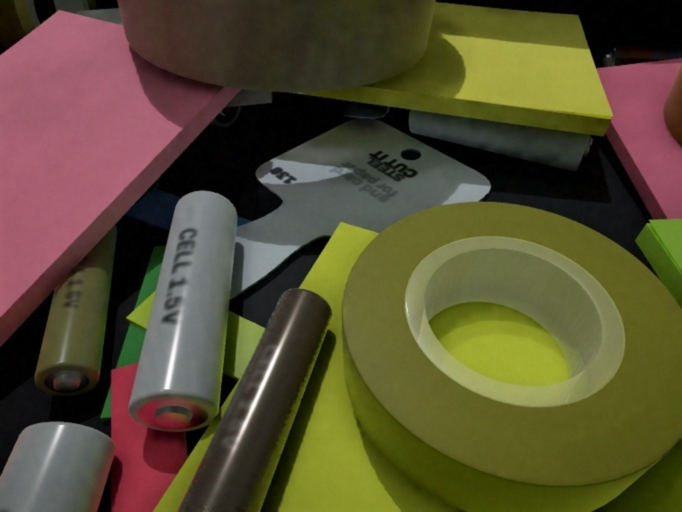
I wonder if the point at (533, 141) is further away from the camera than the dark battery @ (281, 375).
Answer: Yes
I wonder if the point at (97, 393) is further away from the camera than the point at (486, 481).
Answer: Yes
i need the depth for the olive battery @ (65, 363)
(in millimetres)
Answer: 83 mm
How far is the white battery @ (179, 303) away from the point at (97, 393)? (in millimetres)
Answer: 26 mm
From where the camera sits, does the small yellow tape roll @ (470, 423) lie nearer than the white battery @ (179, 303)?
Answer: Yes
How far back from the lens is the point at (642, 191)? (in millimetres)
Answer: 120 mm
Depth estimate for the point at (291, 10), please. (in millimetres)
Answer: 104 mm
